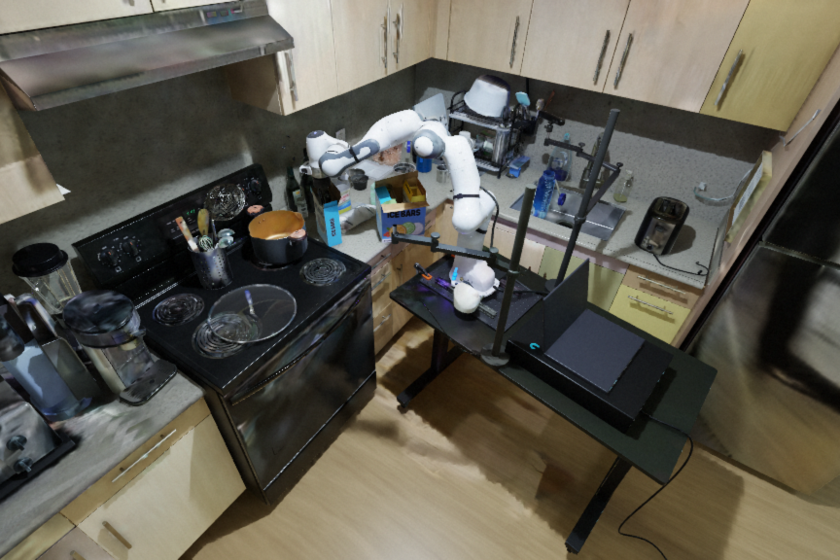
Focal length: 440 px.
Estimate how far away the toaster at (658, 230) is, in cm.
215.6
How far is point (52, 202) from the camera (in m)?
1.14
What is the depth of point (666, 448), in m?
1.41
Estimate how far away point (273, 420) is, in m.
1.67
